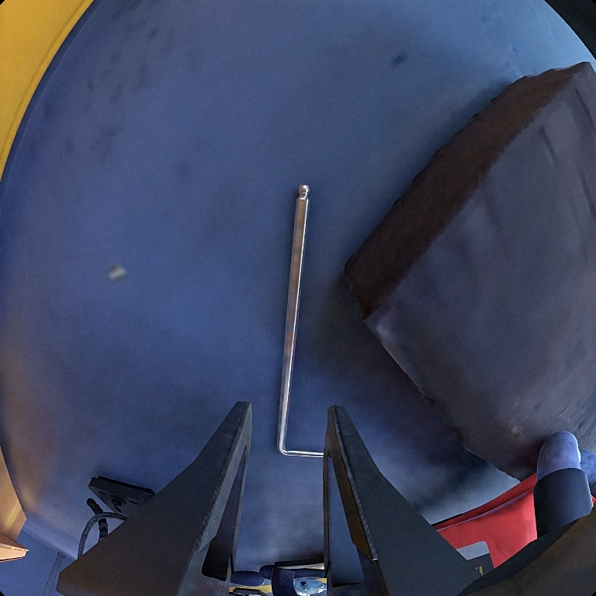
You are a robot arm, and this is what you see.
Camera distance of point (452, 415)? 3.3 inches
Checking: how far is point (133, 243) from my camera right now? 4.0 inches
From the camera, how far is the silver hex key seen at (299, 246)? 3.9 inches
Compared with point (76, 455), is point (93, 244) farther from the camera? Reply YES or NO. NO
